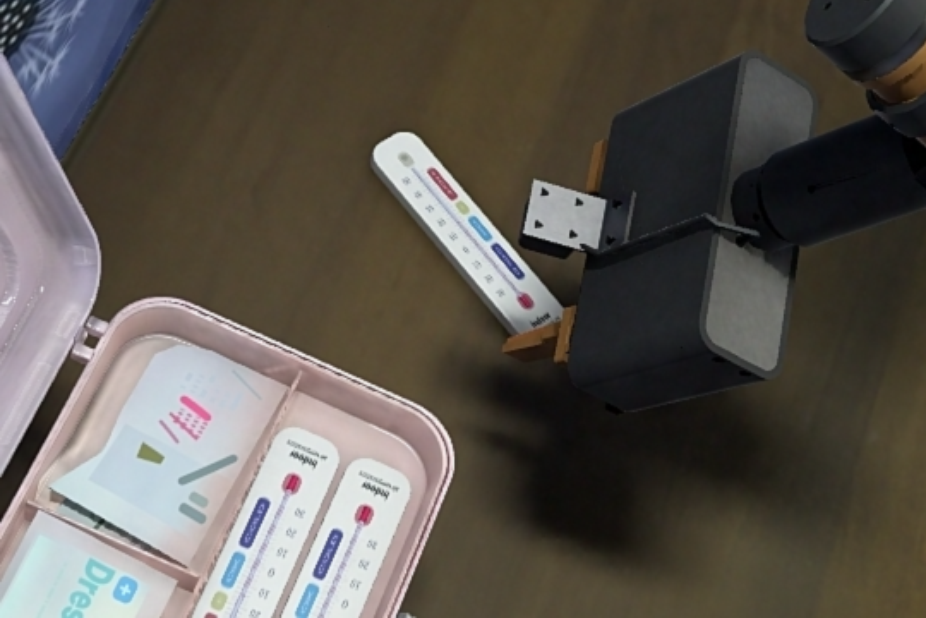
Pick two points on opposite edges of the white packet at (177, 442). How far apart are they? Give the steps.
Real size ≈ 5.7 cm
Opposite edges: (121, 410), (237, 477)
Apparent size = √((237 − 121)² + (477 − 410)²) = 134 px
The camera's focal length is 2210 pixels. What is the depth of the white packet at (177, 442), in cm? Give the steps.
Distance = focal length × real size / apparent size = 2210 × 5.7 / 134 = 94.0 cm
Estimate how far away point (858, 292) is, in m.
1.24
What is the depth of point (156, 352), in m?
0.98
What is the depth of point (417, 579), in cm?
107.6
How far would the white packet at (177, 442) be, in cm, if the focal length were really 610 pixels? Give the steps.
Distance = focal length × real size / apparent size = 610 × 5.7 / 134 = 25.9 cm
